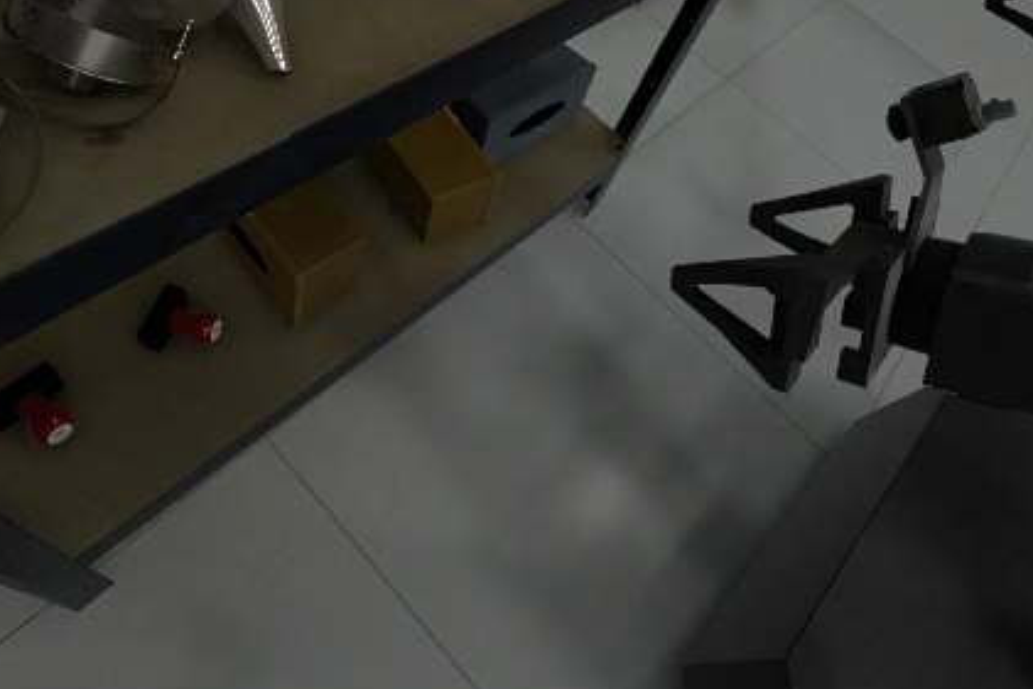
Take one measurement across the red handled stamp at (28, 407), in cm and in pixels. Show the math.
Actual span ≈ 7.2 cm
Edge pixels: (11, 382), (53, 444)
Span in the image = sqrt((53 - 11)^2 + (444 - 382)^2) = 75 px
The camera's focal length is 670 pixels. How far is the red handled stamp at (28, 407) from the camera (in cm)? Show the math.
Distance from the camera = focal length * actual span / span in the image = 670 * 7.2 / 75 = 64.3 cm
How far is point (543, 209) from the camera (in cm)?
94.3
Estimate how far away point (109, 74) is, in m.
0.34
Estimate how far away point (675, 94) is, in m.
1.42
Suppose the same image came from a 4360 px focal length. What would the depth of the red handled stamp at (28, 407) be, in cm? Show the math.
Distance from the camera = focal length * actual span / span in the image = 4360 * 7.2 / 75 = 418.6 cm
